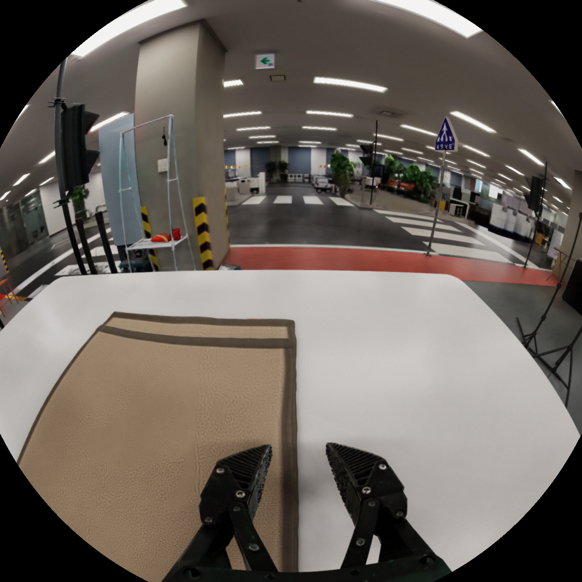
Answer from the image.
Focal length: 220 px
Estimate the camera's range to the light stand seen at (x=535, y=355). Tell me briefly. Estimated at 34.2 inches.
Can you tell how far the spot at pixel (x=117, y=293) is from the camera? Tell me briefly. Looks like 14.8 inches.
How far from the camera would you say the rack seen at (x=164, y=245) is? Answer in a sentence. The camera is 65.5 inches from the rack seen at (x=164, y=245).
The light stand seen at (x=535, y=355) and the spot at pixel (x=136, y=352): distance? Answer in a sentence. I'd say 84.2 inches.
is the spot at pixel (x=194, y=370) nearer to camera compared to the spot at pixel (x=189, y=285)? Yes
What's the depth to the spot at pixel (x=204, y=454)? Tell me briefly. 5.8 inches or so.
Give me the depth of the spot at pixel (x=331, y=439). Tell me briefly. Around 6.7 inches.
